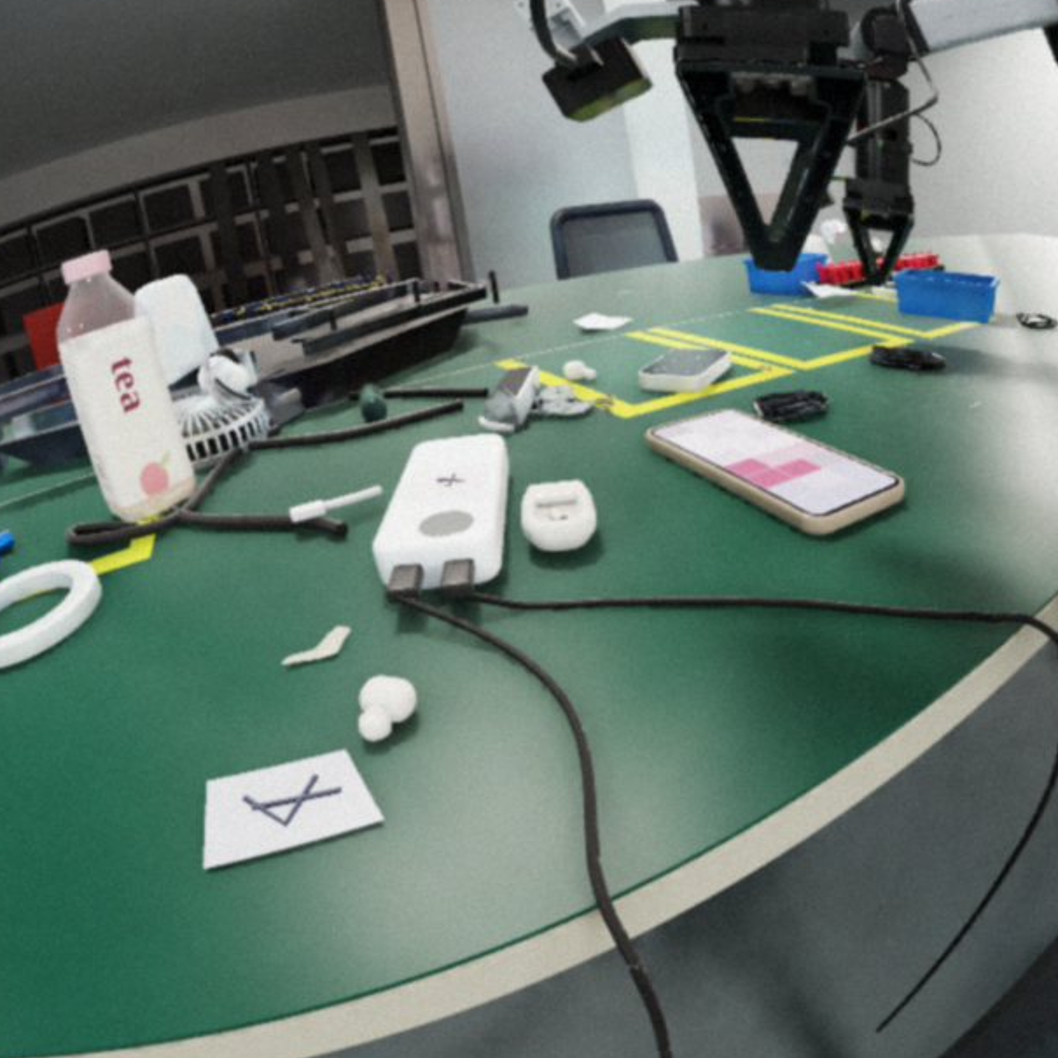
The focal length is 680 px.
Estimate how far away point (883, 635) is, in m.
0.23
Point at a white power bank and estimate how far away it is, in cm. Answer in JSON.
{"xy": [422, 515], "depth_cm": 34.2}
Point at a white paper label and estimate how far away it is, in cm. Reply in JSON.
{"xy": [327, 784], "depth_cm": 21.5}
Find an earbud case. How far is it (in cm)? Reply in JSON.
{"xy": [567, 508], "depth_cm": 34.9}
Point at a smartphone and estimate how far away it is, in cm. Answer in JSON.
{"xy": [731, 443], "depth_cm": 40.0}
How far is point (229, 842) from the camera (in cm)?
19.4
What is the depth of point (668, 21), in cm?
22.4
